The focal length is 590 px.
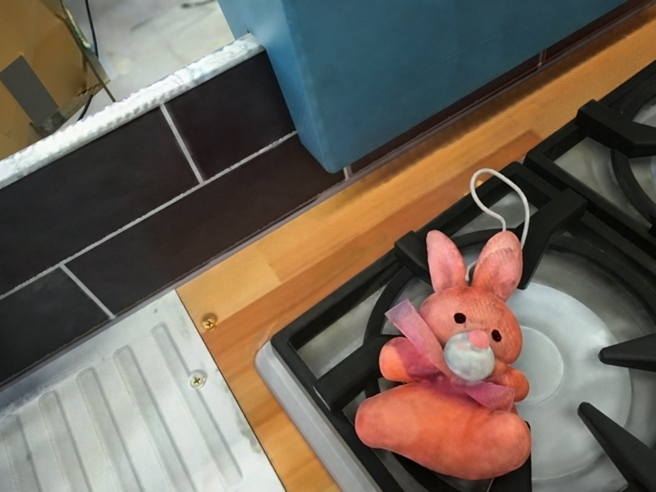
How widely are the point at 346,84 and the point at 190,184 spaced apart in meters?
0.082

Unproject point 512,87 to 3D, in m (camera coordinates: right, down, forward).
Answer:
(0.104, -0.089, 0.327)

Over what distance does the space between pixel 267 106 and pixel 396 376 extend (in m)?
0.121

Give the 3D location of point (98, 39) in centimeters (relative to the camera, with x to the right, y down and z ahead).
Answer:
(-57.5, -51.7, 147.5)

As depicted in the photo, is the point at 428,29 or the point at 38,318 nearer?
the point at 428,29

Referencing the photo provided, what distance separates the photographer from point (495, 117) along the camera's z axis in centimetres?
31.9

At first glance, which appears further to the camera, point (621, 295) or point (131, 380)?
point (131, 380)

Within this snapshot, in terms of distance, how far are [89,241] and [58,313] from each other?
41mm

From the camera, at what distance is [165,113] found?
0.219 meters

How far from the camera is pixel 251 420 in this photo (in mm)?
245

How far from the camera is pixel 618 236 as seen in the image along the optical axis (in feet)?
0.766

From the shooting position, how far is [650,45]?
0.331 m

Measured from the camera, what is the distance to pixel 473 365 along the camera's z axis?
7.08 inches

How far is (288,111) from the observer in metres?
0.251

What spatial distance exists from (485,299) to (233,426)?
4.66 inches

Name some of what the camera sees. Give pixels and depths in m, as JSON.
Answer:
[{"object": "orange-pink plush toy", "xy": [473, 388], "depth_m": 0.185}]

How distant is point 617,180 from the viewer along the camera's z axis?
0.836 feet

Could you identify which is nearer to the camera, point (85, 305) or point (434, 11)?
point (434, 11)
